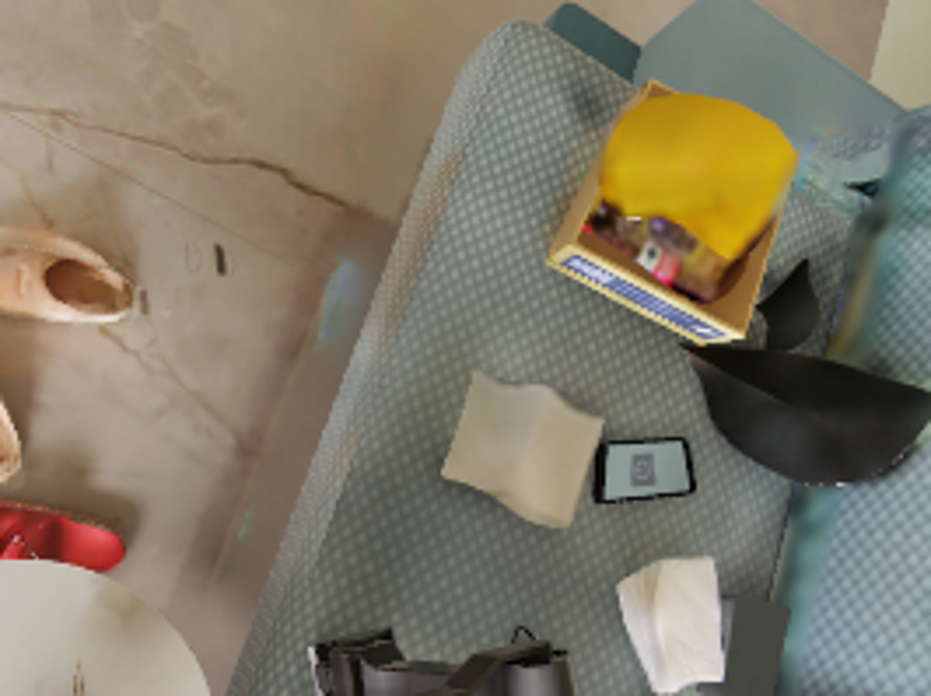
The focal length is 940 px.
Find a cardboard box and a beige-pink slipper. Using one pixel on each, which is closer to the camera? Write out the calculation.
Cardboard box: pixel (687, 159), depth ≈ 122.3 cm
Beige-pink slipper: pixel (71, 292), depth ≈ 139.7 cm
Comparison: 122.3 < 139.7
Answer: cardboard box
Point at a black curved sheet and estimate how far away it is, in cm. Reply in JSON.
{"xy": [778, 410], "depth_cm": 124.7}
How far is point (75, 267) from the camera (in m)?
1.392
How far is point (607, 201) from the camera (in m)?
1.169
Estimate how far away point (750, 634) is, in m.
1.185
